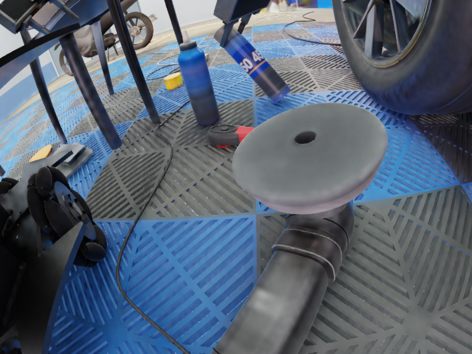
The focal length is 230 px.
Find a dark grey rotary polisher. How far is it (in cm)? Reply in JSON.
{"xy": [304, 179], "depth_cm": 16.5}
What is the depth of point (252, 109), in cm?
58.6
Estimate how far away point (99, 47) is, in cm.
78.7
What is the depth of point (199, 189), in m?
0.404
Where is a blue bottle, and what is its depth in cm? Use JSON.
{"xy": [196, 68], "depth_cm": 44.7}
